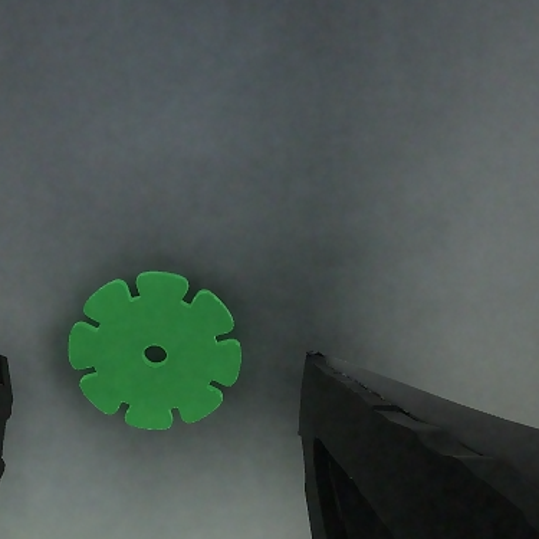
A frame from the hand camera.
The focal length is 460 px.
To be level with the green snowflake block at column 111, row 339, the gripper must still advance 13 millimeters.
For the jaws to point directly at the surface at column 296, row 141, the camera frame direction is up.
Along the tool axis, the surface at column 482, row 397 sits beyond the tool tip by 14 millimeters.
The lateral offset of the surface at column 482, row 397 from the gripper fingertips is 65 millimeters to the right.
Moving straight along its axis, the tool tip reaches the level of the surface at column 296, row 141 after 19 millimeters.
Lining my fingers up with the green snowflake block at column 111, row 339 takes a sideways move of 10 millimeters to the left.
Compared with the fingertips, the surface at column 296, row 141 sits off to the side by 24 millimeters to the right.
